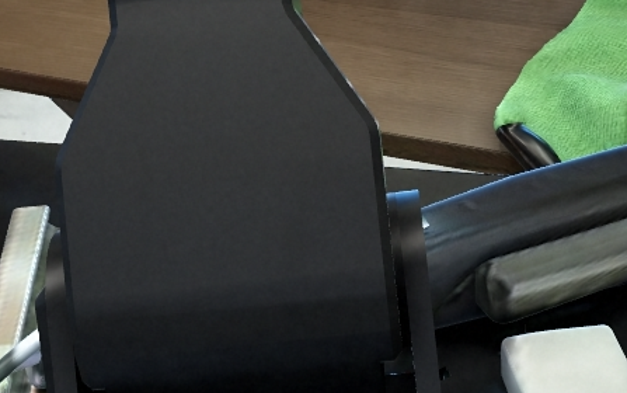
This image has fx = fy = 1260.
I'd like to know the distance between the spot at pixel (121, 18) and the spot at pixel (302, 156). (in centimetres)
Approx. 4.8 centimetres

Say whether the spot at pixel (201, 263) is located less than 40 centimetres from the camera that shot this.
Yes

Camera-to-spot at pixel (211, 242) range, in centimetres?
Approx. 25.8 centimetres

If I drew a straight line from the spot at pixel (227, 128) to the spot at pixel (164, 386), how long would it be, in centimetres?
Approx. 5.6 centimetres

